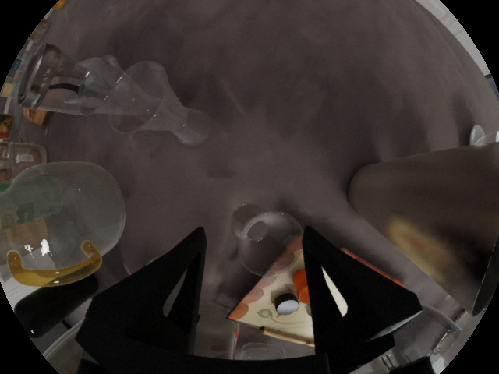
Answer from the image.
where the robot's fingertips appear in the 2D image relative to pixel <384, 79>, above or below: below
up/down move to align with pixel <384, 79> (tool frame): up: 11.6 centimetres
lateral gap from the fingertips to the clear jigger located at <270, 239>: right: 1.3 centimetres
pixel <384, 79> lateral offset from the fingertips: right: 17.3 centimetres
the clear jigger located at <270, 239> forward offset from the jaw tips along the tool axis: 2.3 centimetres
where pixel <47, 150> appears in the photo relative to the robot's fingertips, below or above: above
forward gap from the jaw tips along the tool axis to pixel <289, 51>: 15.2 centimetres
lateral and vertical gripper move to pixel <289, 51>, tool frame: right: 4.2 centimetres and up: 12.9 centimetres
